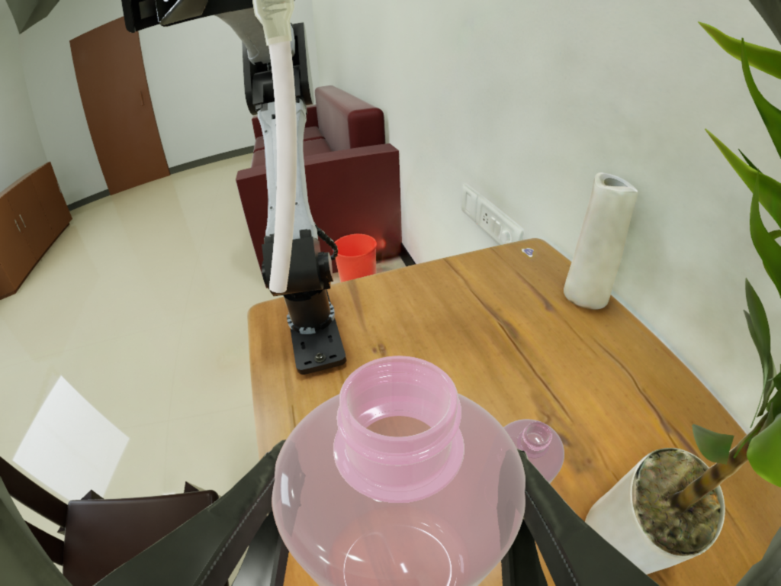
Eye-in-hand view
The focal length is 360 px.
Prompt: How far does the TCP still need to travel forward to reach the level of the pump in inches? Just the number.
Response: 1.7

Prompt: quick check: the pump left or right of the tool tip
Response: left

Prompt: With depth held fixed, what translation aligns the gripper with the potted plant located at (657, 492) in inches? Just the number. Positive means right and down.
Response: [8.4, 6.0]

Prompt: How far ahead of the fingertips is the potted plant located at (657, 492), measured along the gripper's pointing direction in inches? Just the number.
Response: 2.2

